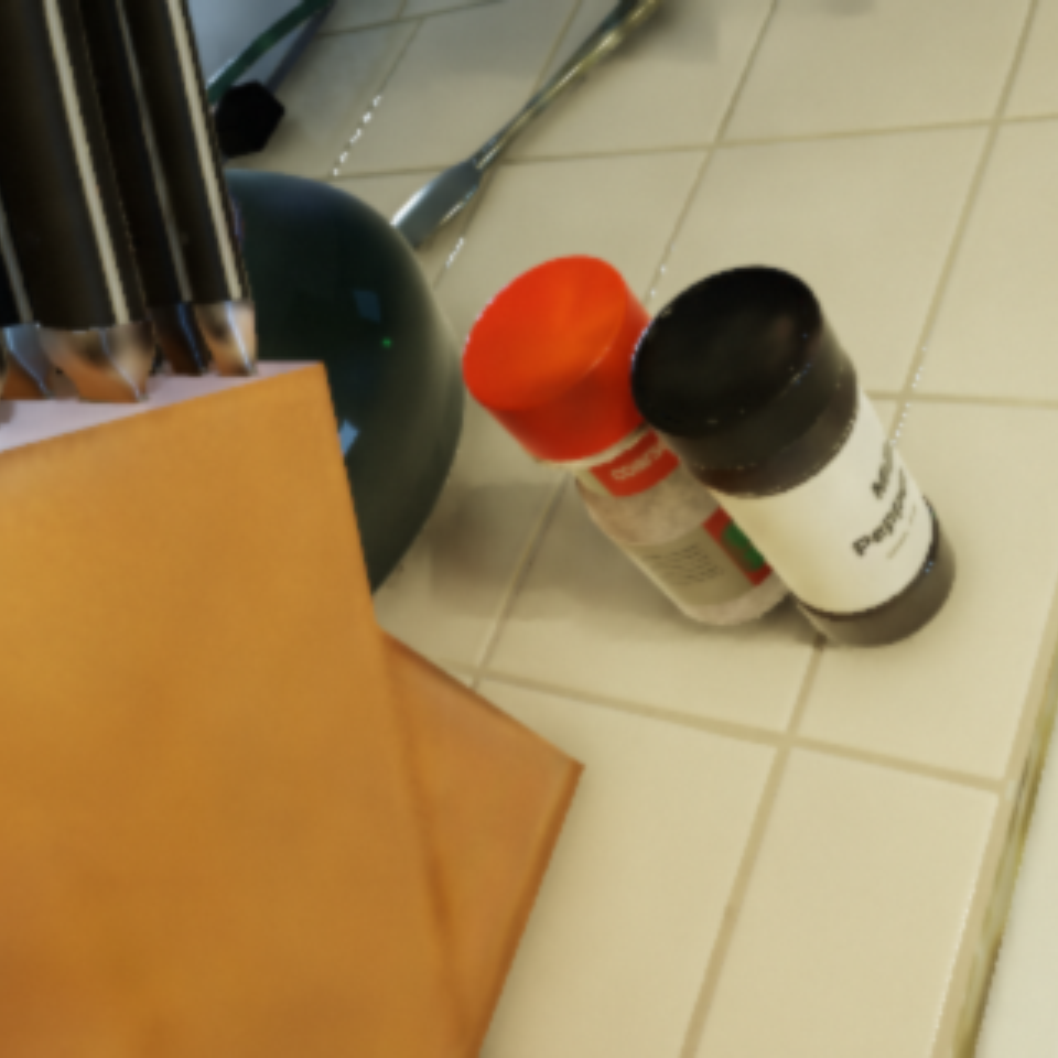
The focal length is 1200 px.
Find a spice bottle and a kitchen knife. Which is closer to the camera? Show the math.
Spice bottle: pixel (848, 583), depth ≈ 29.5 cm
Kitchen knife: pixel (51, 229), depth ≈ 22.0 cm
Compare the depths: 22.0 < 29.5
Answer: kitchen knife
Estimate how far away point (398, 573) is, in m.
0.423
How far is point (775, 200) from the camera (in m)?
0.431
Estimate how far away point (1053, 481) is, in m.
0.326
